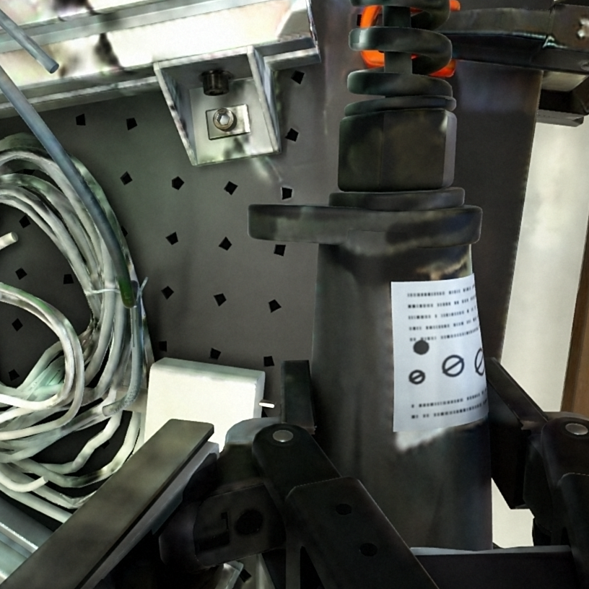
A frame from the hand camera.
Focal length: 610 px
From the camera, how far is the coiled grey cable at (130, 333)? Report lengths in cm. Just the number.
27.6
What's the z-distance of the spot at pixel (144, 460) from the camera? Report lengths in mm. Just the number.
105
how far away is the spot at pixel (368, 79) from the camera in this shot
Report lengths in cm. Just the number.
12.9
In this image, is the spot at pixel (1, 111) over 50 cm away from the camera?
nope
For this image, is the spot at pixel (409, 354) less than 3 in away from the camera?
nope
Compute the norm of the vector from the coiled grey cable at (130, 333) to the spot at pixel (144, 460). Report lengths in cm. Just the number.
17.8
